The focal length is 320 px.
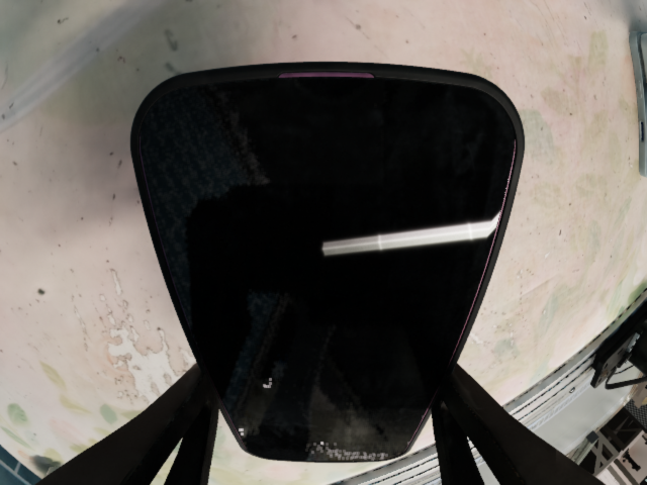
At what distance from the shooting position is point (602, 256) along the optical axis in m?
0.227

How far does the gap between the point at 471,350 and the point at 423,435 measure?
114 mm

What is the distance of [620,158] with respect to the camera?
0.190m

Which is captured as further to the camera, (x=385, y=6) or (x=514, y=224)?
(x=514, y=224)

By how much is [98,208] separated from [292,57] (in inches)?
4.82

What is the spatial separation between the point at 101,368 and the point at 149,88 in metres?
0.180

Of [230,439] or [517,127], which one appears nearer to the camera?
[517,127]

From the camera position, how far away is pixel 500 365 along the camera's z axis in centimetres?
24.4

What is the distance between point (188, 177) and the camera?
53 millimetres

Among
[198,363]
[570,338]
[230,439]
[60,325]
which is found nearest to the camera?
[198,363]

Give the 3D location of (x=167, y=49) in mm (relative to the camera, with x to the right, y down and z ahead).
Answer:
(-72, -89, 114)

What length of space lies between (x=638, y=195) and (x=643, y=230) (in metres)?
0.063

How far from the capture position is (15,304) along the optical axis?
139 millimetres

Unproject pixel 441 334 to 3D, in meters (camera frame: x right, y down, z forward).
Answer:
(0.029, 0.023, 0.073)

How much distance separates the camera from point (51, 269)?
0.138 meters

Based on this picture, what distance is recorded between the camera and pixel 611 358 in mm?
283

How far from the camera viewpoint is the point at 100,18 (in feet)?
0.324
